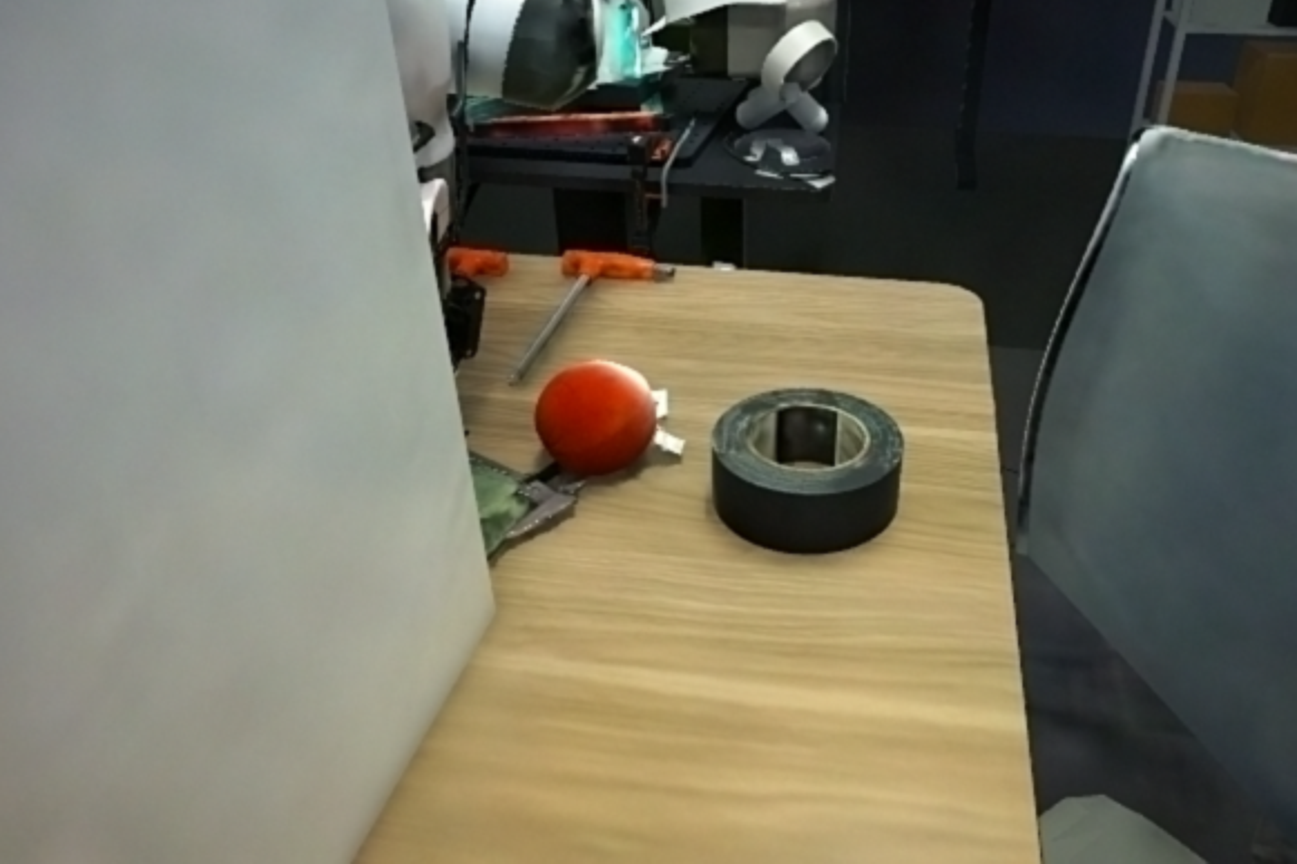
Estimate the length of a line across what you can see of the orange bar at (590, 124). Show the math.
True span ≈ 22.8 cm
Opposite edges: (473, 129), (676, 121)
Apparent span = sqrt((676 - 473)^2 + (129 - 121)^2) = 203 px
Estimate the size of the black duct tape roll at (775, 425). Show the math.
True span ≈ 12.2 cm
Opposite edges: (712, 471), (901, 471)
Apparent span = 901 - 712 = 189 px
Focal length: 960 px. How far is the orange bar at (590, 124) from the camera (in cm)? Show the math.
Distance from the camera = focal length * true span / apparent span = 960 * 22.8 / 203 = 107.8 cm
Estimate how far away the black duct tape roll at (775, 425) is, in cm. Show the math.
Distance from the camera = focal length * true span / apparent span = 960 * 12.2 / 189 = 62.0 cm
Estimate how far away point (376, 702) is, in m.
0.431
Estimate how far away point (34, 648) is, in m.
0.253
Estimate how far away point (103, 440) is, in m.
0.270
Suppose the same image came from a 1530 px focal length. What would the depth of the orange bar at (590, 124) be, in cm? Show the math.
Distance from the camera = focal length * true span / apparent span = 1530 * 22.8 / 203 = 171.8 cm
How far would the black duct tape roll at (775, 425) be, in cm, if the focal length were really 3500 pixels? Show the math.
Distance from the camera = focal length * true span / apparent span = 3500 * 12.2 / 189 = 225.9 cm
